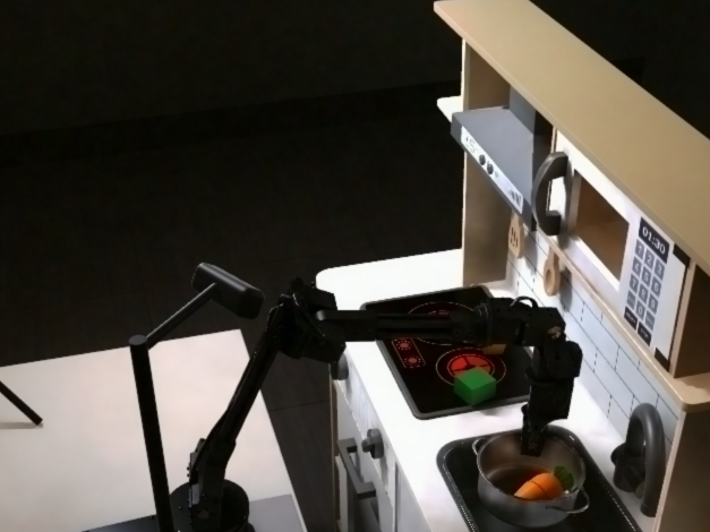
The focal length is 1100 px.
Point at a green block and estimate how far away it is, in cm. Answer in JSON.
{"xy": [477, 384], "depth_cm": 137.6}
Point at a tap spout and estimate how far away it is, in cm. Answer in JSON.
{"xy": [640, 421], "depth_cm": 118.7}
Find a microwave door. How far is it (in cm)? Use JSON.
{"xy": [621, 268], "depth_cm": 107.1}
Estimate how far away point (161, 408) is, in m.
1.603
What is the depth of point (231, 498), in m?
1.307
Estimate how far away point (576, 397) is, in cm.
139.7
